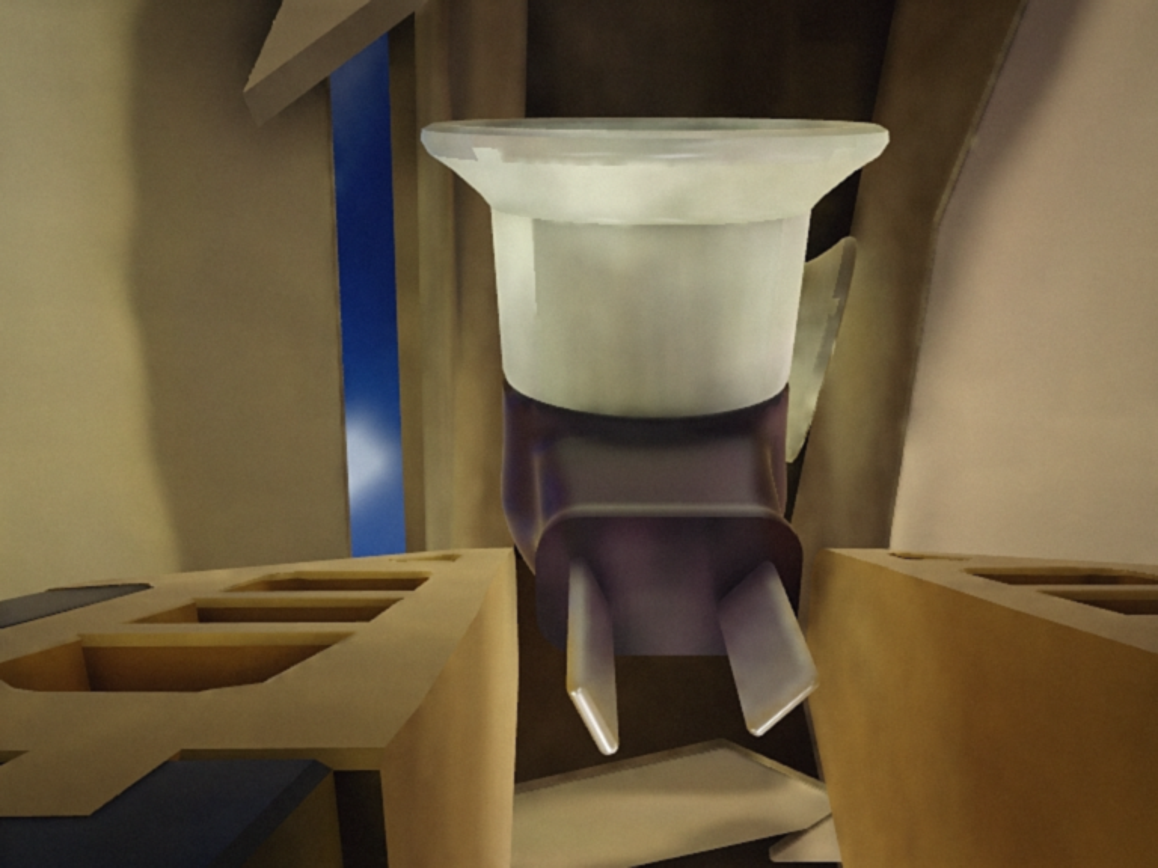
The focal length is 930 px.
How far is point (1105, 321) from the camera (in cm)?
11.0
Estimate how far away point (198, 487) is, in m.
0.133
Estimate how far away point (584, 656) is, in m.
0.065
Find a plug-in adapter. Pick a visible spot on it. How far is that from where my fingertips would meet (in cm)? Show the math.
Where the fingertips would meet: at (663, 598), depth ~ 8.5 cm
Plug-in adapter: at (658, 267), depth ~ 8.8 cm
Ahead = object depth - fingertip depth = 8.8 - 8.5 = 0.3 cm
Right of the fingertips ~ 0.0 cm
Down from the fingertips ~ -3.1 cm
Total distance = sqrt(ahead**2 + right**2 + down**2) = sqrt(0.3**2 + 0.0**2 + (-3.1)**2) = 3.1 cm
